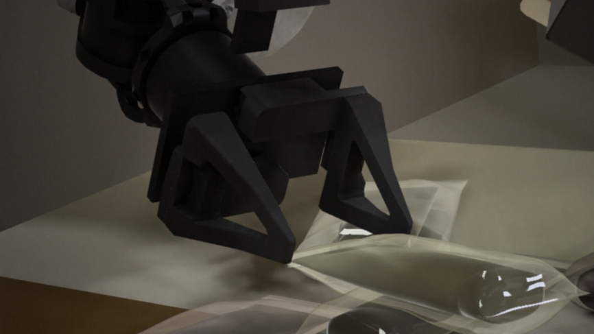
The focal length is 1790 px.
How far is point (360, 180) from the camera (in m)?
0.94
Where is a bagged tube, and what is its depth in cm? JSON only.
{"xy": [483, 295], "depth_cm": 74.9}
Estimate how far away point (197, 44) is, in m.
0.94
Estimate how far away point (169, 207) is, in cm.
88.3
